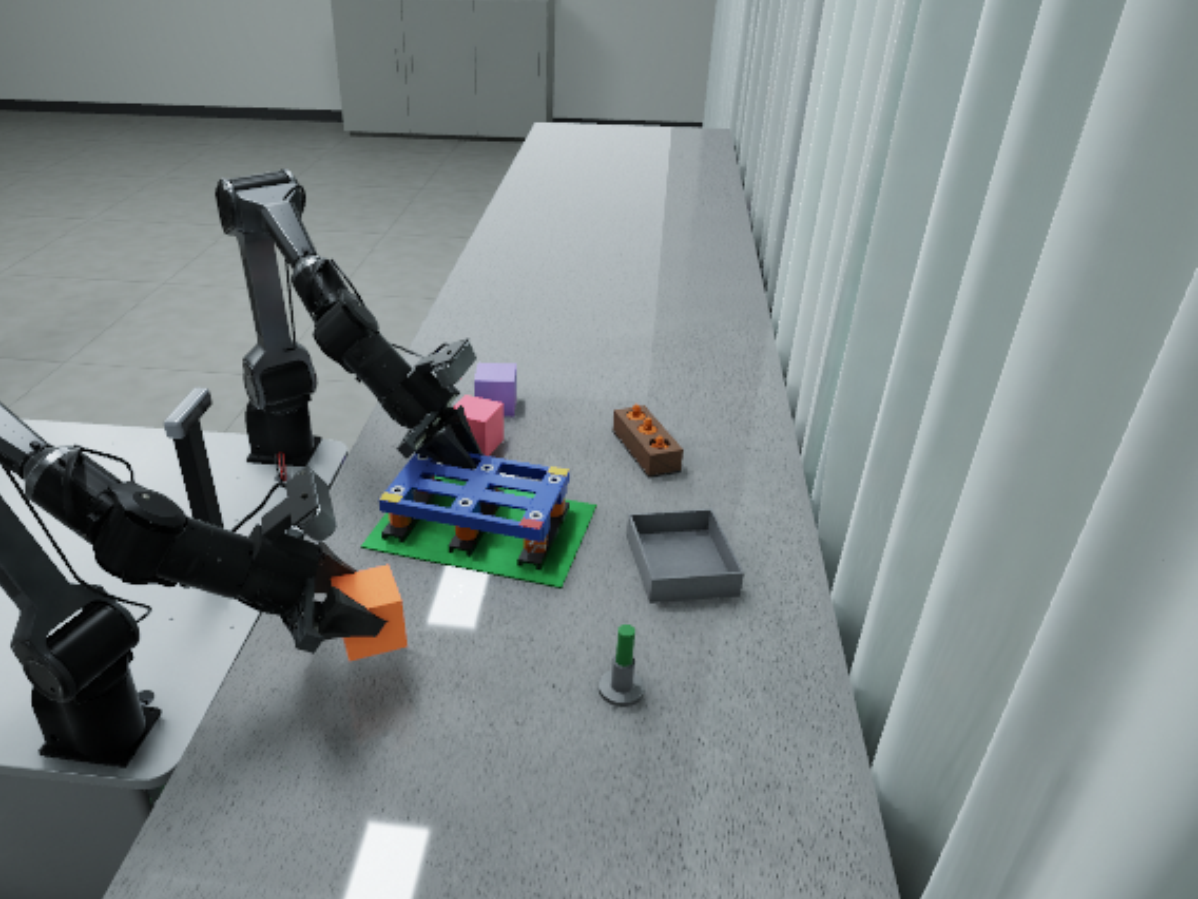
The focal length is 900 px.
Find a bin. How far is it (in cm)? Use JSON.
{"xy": [688, 549], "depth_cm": 108.0}
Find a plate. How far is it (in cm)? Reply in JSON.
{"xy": [498, 553], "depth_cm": 107.2}
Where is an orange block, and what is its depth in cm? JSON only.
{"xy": [372, 581], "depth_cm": 87.9}
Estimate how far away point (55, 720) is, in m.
0.923
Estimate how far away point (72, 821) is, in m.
1.234
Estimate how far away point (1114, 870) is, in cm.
43.7
